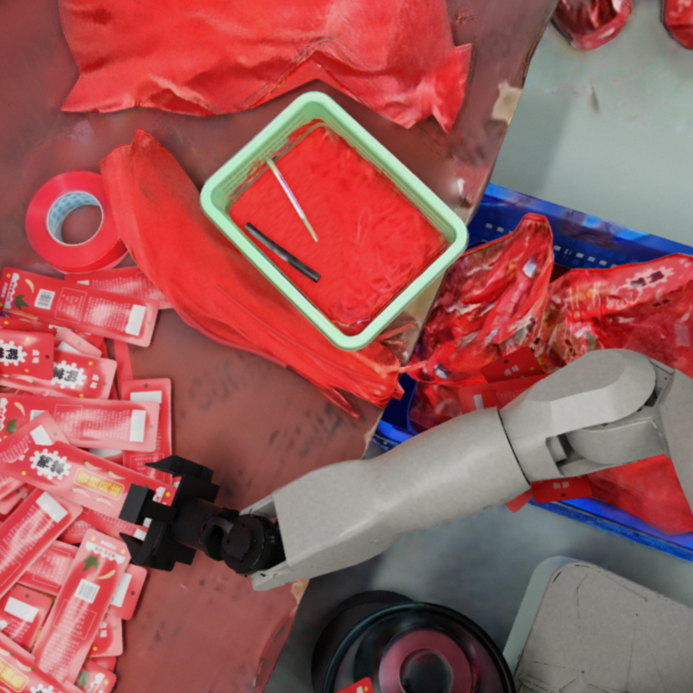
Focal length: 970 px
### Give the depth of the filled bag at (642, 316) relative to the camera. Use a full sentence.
In camera coordinates, the filled bag at (642, 316) has a depth of 4.4 ft.

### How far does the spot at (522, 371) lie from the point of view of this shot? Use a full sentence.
The spot at (522, 371) lies at roughly 4.0 ft from the camera.

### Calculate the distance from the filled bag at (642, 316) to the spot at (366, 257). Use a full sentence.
The 3D distance between the filled bag at (642, 316) and the spot at (366, 257) comes to 1.3 ft.

